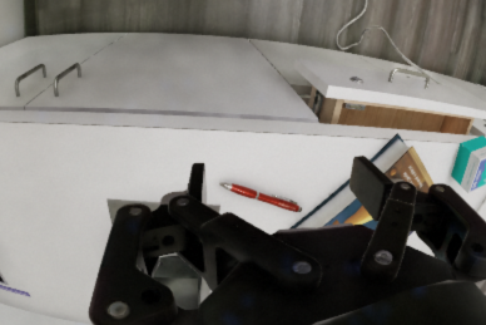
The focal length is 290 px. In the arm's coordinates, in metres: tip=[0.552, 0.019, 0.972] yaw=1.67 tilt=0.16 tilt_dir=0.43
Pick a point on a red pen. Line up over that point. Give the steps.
Red pen: at (224, 185)
Spot straight below the gripper: (212, 16)
Gap right in the image ≈ -0.023 m, ignoring height (the point only appears right of the landing spot because of the viewpoint)
Gap up in the image ≈ -0.137 m
Image right, in the arm's axes = (cos(yaw), sin(yaw)) = (cos(1.67), sin(1.67)) = (-0.099, 0.995)
Image up, in the arm's axes = (-sin(yaw), cos(yaw)) = (-0.995, -0.099)
Move = gap right · image right + gap up · image up = -0.023 · (-0.099, 0.995) + (-0.137) · (-0.995, -0.099) = (0.139, -0.009) m
Target = tip + move = (0.552, 0.019) + (0.139, -0.009) = (0.691, 0.010) m
Distance to move = √(0.139² + (-0.009)²) = 0.139 m
Lined up already (within 0.02 m)? 0.139 ≥ 0.02, so no
